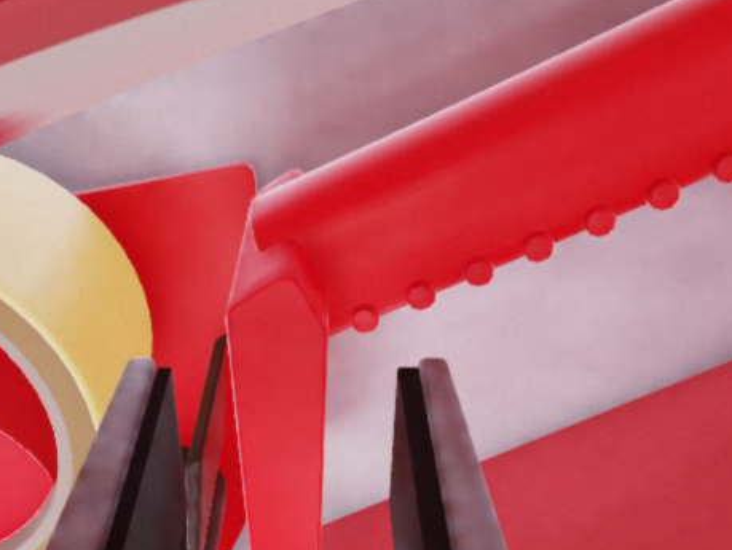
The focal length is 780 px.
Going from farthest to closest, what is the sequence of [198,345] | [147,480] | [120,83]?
[198,345], [147,480], [120,83]

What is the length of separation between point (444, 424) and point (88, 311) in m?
0.078

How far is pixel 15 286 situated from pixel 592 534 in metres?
0.132

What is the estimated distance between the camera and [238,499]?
0.696 feet

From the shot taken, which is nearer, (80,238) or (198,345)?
(80,238)

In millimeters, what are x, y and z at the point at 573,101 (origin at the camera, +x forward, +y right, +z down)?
(131, 34, -29)

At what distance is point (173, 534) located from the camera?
113mm

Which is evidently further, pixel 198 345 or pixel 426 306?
pixel 198 345

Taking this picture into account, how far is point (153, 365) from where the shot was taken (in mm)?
111

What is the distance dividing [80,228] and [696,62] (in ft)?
0.389

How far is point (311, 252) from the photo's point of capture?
14.0cm

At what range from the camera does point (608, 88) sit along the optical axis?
13.0 cm

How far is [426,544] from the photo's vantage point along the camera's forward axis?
0.284 feet

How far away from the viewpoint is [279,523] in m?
0.149

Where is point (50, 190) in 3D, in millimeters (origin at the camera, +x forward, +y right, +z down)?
(161, -66, -18)

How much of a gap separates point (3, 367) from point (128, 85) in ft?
0.513

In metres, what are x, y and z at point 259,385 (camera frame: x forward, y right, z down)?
(0.135, -0.019, 0.019)

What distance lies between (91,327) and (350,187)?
56mm

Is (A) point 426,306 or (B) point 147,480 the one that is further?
(A) point 426,306

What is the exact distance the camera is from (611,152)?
0.134 metres

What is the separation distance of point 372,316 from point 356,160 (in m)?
0.029

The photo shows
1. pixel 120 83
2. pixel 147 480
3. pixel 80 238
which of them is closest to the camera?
pixel 120 83

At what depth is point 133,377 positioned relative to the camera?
10.8cm
